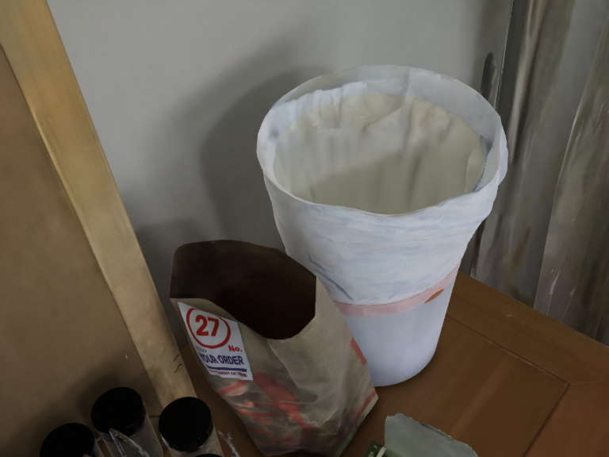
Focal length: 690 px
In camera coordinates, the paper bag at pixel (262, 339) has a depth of 60 cm.
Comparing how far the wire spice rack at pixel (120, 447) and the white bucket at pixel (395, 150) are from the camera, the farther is the white bucket.
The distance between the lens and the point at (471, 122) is 72 cm.
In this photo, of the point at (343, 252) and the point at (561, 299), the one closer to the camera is the point at (343, 252).
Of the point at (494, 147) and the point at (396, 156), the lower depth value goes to the point at (494, 147).
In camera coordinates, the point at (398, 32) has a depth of 107 cm.
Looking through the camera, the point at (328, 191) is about 85 cm away.
